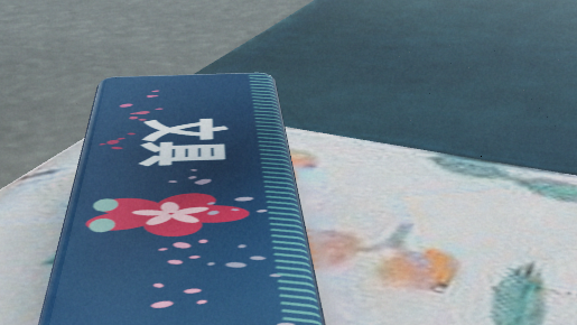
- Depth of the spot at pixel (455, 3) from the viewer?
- 590 mm
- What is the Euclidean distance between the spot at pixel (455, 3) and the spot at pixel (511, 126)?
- 156 mm
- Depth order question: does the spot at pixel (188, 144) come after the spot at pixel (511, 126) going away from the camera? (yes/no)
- no
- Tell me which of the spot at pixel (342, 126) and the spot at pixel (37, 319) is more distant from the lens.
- the spot at pixel (342, 126)
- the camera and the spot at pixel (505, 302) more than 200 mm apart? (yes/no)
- yes
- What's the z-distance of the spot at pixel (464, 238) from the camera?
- 363 mm
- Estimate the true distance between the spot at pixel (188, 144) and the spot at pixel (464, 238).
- 85 mm
